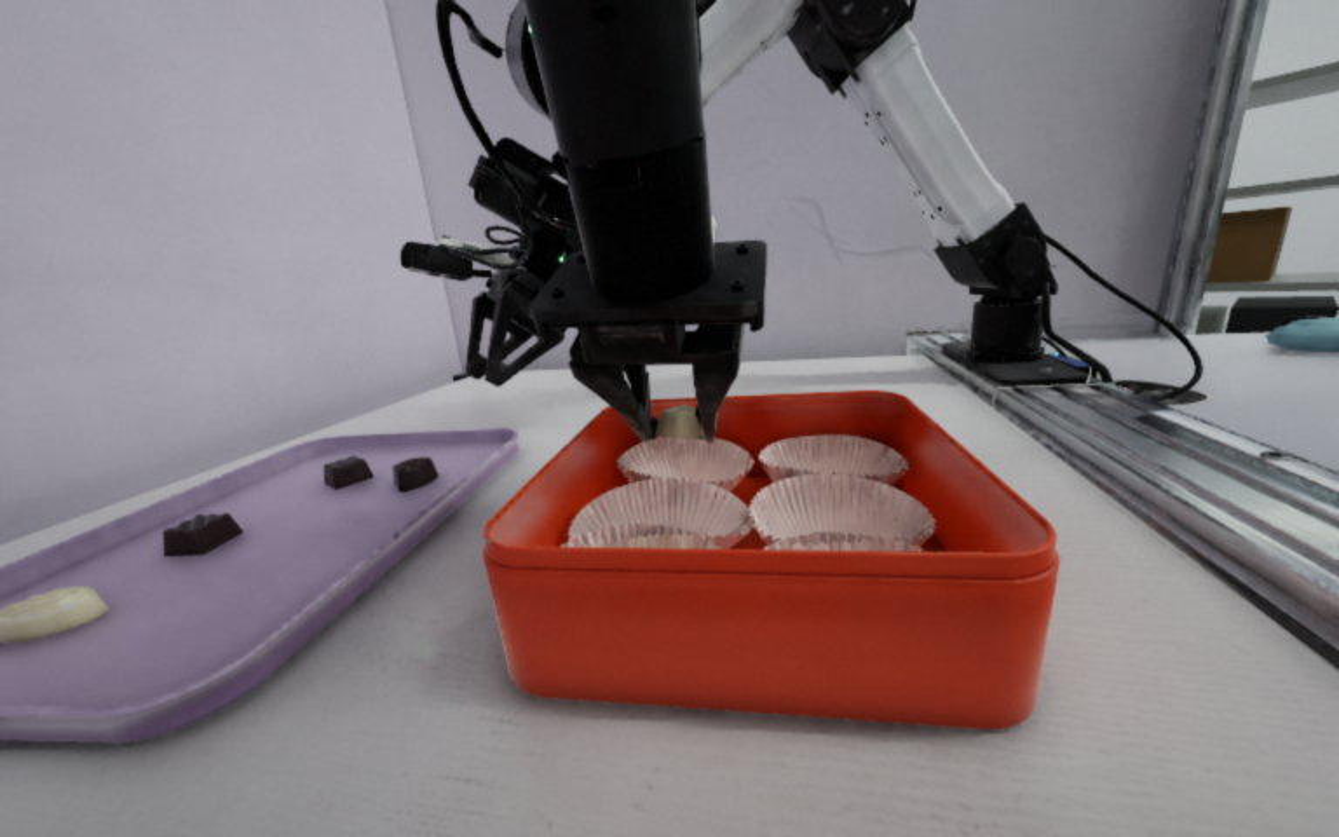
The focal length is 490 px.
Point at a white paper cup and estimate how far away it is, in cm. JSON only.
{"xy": [836, 450], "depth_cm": 31.4}
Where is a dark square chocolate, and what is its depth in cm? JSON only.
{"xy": [203, 529], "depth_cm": 29.5}
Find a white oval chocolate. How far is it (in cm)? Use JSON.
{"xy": [53, 621], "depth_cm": 22.9}
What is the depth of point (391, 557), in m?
0.26
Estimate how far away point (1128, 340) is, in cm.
64.8
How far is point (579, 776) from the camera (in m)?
0.14
